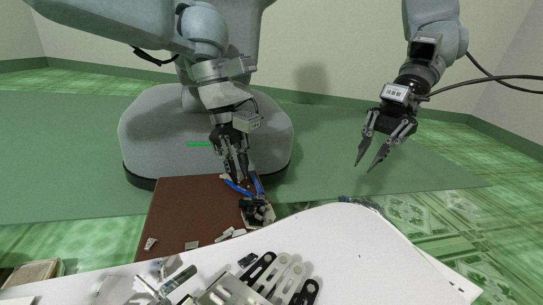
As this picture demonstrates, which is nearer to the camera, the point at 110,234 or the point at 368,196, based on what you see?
the point at 110,234

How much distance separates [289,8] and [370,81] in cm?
88.5

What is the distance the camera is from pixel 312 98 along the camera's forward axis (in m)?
2.000

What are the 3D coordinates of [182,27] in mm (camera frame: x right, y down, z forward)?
(-151, -213, 382)

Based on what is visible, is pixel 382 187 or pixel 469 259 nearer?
pixel 469 259

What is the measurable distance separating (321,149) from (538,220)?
87.3 centimetres

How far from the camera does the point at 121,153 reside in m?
0.916

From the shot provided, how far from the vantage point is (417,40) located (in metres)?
0.383

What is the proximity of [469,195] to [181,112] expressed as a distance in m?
1.205

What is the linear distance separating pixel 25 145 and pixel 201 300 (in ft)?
3.851

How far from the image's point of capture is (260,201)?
0.475 meters

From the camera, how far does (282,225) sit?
12.93 inches

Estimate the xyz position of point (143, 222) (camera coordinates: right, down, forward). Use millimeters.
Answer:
(-361, 197, 633)

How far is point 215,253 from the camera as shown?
0.276 metres

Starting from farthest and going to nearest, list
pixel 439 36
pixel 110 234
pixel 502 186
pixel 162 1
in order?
pixel 502 186 → pixel 110 234 → pixel 439 36 → pixel 162 1

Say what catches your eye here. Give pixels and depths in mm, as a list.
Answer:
- blue side cutters (241, 190): 527 mm

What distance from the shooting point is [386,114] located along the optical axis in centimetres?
42.9

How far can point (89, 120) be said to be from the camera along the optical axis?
1.144 metres
